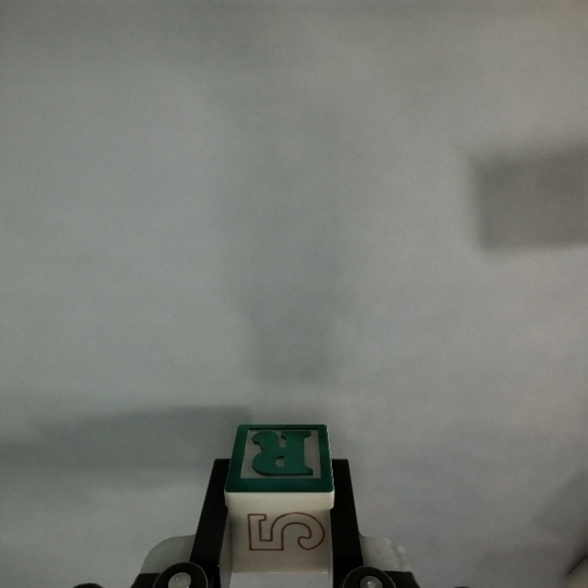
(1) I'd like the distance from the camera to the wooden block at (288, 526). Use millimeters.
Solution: ~120 millimeters
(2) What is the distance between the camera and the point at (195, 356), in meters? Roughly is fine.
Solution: ~0.15 meters
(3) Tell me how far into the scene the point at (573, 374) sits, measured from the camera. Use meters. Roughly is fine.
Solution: ~0.16 meters
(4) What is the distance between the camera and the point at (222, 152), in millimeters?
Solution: ~131 millimeters
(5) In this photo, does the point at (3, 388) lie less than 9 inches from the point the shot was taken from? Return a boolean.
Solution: True
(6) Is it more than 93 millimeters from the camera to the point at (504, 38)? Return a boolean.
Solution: True
